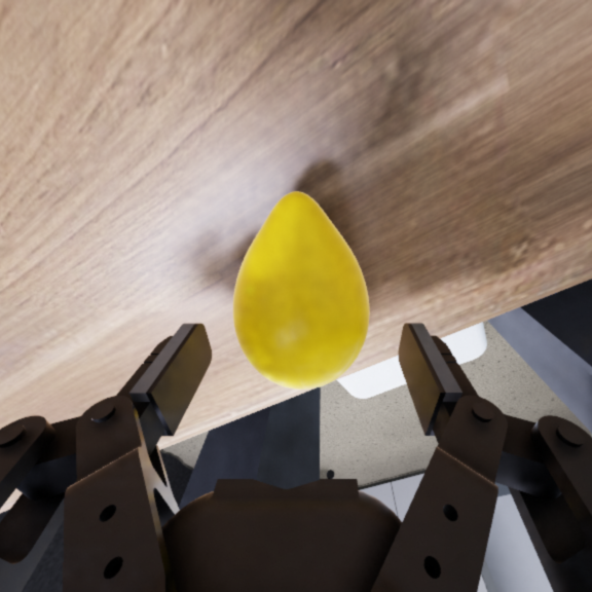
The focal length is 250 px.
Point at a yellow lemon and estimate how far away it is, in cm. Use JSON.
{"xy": [326, 329], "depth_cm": 8.7}
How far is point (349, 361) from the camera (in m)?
0.102
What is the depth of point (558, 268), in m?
0.137
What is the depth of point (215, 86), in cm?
9.8
